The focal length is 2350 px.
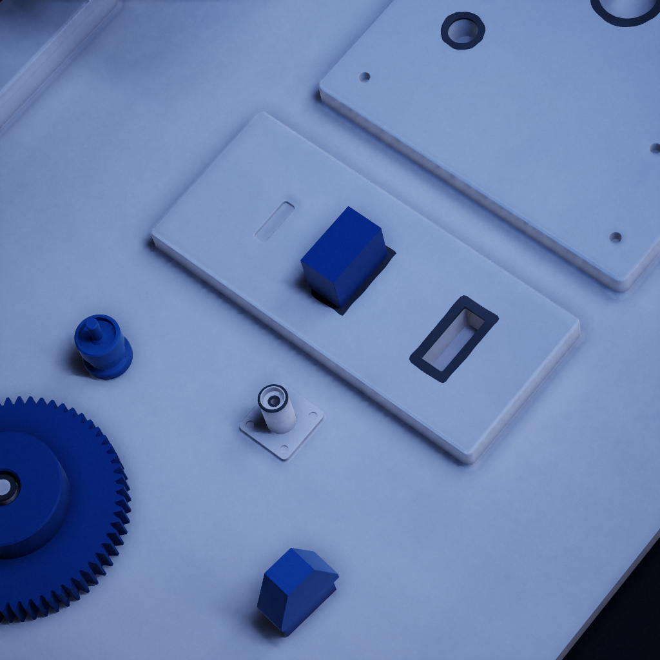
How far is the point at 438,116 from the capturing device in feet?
2.208

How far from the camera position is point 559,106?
0.669 m

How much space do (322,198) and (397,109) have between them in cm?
3.5

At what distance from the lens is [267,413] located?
63.2cm

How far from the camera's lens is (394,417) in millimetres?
643

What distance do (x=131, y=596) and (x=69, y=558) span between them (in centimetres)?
2.0

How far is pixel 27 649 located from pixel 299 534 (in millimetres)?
79

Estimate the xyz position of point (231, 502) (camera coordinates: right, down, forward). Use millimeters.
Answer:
(-27, 47, 639)

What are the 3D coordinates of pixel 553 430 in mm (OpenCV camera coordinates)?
(60, 27, 636)

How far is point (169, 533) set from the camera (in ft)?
2.092

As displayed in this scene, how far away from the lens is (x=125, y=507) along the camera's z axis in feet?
2.093

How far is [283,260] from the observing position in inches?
25.97

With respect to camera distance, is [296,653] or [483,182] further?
[483,182]

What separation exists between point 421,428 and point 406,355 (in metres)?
0.021

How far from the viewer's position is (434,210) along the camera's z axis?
2.198 feet

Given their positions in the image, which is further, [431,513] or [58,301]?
[58,301]
